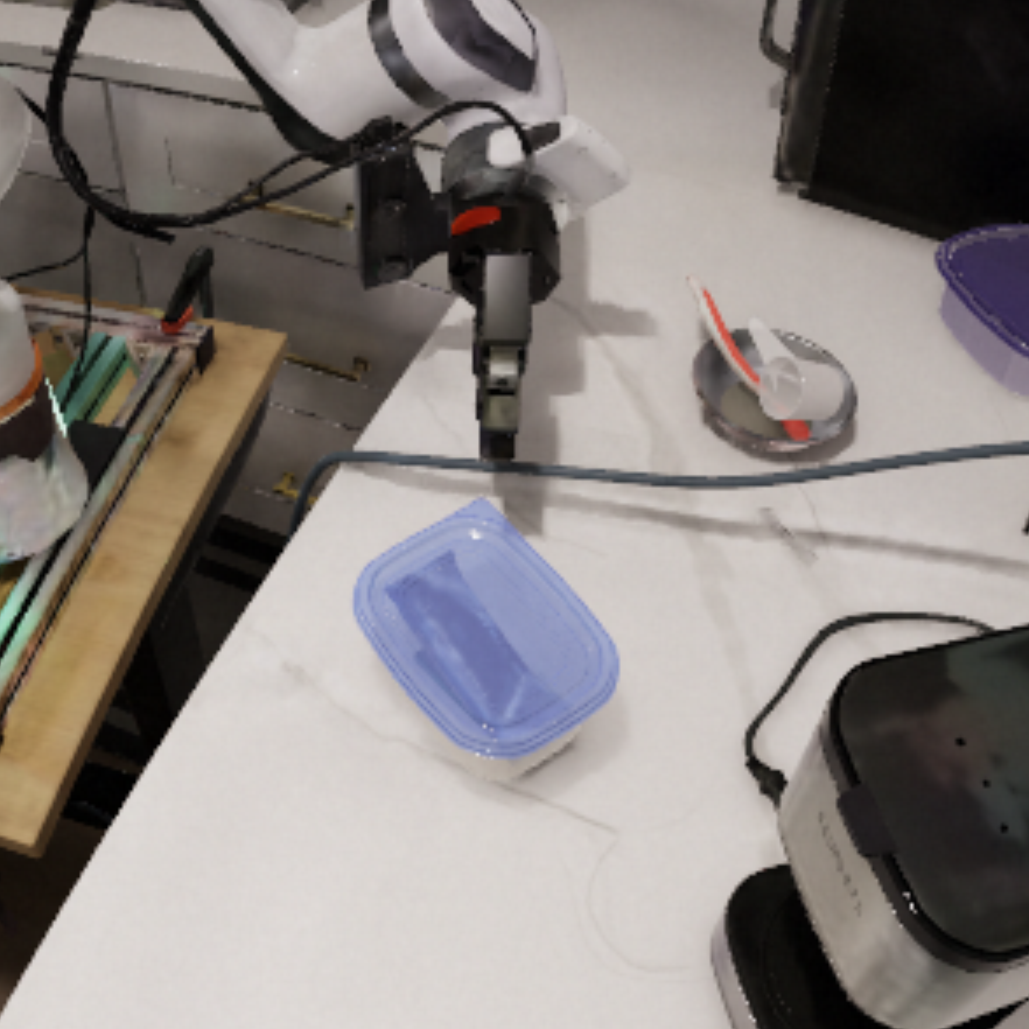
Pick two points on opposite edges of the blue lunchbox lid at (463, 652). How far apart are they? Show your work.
Real size ≈ 11.6 cm
Opposite edges: (409, 696), (559, 576)
Apparent size = √((559 - 409)² + (696 - 576)²) = 192 px
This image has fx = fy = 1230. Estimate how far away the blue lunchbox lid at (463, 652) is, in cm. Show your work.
Distance = focal length × real size / apparent size = 1230 × 11.6 / 192 = 74.3 cm
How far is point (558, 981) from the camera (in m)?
0.670
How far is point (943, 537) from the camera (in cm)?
88.4
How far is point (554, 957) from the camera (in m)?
0.678
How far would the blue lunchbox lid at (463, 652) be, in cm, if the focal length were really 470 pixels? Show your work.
Distance = focal length × real size / apparent size = 470 × 11.6 / 192 = 28.4 cm
